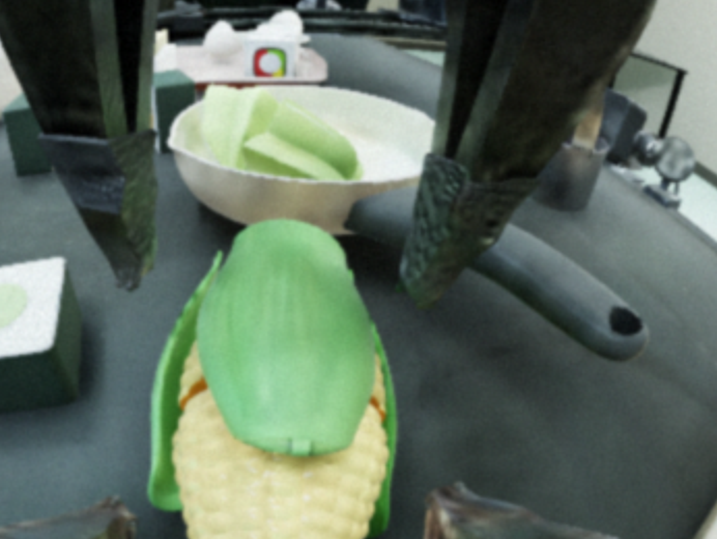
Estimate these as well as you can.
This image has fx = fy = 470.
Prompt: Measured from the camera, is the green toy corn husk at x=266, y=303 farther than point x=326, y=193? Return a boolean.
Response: False

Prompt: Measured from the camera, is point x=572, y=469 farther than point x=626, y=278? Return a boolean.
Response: False

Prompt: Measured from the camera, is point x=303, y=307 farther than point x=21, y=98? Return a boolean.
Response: False

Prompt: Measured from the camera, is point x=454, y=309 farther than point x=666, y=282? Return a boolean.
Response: False

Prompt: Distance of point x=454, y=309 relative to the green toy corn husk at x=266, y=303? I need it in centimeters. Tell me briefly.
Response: Somewhere around 9.1 centimeters.

